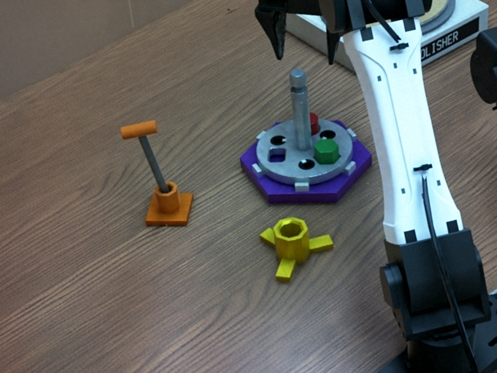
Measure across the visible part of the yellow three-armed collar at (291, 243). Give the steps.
Actual size ≈ 5.1 cm
Edges: (276, 224), (305, 260)
Size in pixels = sqrt((305 - 276)^2 + (260 - 224)^2) = 46 px
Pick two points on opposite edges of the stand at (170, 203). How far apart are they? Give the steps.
Actual size ≈ 4.9 cm
Edges: (165, 224), (175, 184)
Size in pixels = sqrt((175 - 165)^2 + (224 - 184)^2) = 41 px
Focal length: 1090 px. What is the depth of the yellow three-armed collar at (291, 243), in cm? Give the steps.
Depth = focal length * actual size / size in pixels = 1090 * 5.1 / 46 = 120.8 cm
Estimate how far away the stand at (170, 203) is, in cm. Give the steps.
Depth = focal length * actual size / size in pixels = 1090 * 4.9 / 41 = 130.3 cm
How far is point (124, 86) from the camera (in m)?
1.510
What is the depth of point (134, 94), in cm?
149.2
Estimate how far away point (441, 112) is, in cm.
138.8
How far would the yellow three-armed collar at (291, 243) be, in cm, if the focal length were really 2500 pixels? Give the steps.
Depth = focal length * actual size / size in pixels = 2500 * 5.1 / 46 = 277.2 cm
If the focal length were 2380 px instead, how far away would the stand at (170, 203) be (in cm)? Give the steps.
Depth = focal length * actual size / size in pixels = 2380 * 4.9 / 41 = 284.4 cm
